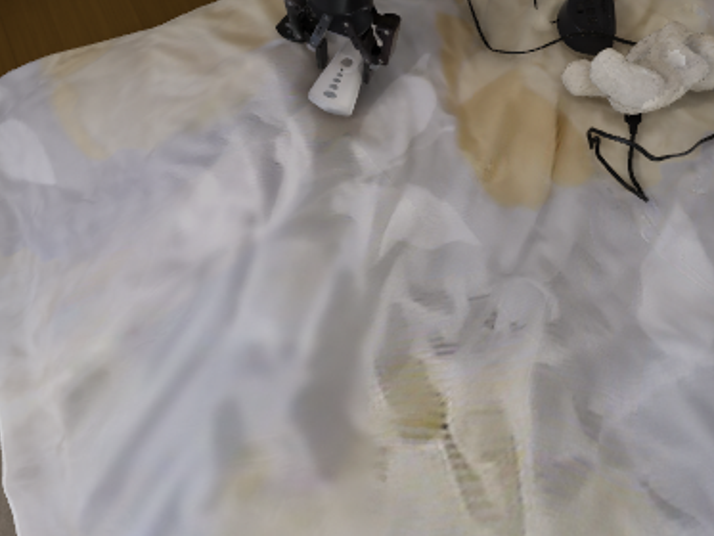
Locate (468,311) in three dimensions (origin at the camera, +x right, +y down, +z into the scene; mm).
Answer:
(122, 47, 619)

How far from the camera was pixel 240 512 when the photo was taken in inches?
21.91

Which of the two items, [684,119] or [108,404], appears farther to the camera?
[684,119]

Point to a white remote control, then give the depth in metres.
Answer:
(345, 69), 0.747 metres

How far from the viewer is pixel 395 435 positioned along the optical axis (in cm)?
56.9

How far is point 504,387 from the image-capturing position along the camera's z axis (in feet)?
1.888

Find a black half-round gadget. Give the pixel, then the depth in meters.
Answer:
(598,16), 0.746 meters

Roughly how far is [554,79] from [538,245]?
0.812 ft

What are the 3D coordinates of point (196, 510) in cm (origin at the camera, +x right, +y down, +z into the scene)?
(-15.9, 24.0, 56.3)

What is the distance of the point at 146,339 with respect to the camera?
25.61 inches

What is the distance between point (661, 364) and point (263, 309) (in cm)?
42.7

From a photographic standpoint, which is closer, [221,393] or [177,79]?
[221,393]

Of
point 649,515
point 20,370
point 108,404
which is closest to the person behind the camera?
point 649,515

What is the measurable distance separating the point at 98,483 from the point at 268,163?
41.1 centimetres

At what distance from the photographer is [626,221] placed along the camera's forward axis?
657 millimetres

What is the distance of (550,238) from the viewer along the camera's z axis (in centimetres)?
64.1

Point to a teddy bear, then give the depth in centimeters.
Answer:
(699, 58), 65.1 centimeters

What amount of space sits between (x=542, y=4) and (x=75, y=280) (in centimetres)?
71.7

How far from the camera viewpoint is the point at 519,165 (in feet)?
2.308

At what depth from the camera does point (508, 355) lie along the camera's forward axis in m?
0.588
